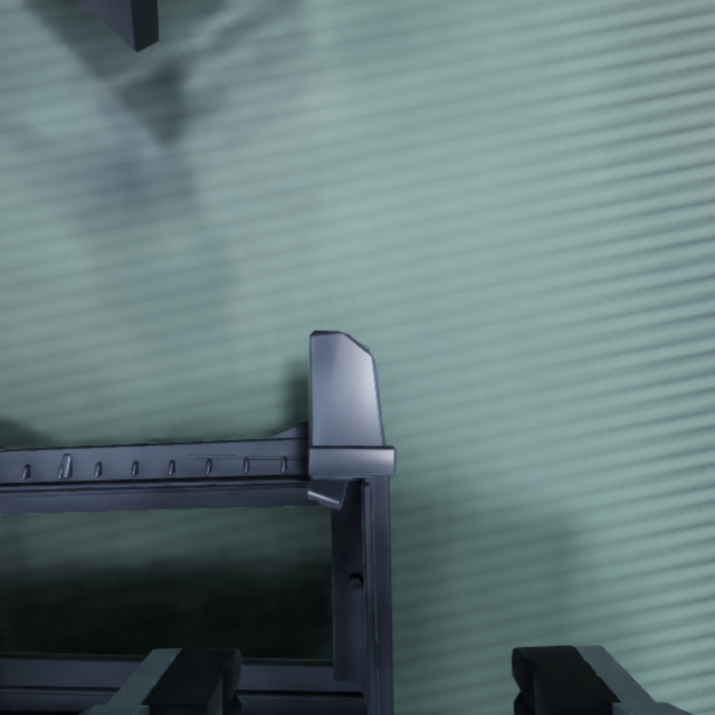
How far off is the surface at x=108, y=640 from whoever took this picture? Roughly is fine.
The depth is 0.16 meters.
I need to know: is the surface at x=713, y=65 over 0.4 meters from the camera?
no
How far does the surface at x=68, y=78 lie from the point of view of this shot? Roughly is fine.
About 0.16 meters from the camera.
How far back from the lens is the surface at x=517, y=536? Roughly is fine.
0.16 meters.
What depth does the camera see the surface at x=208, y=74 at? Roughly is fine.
Depth: 0.16 meters.
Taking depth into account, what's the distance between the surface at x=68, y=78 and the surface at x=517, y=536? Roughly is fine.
Looks like 0.23 meters.
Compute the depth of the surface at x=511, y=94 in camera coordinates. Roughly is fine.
Estimated at 0.16 meters.
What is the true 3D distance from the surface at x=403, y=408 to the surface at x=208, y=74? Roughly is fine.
Around 0.14 meters, point to point.
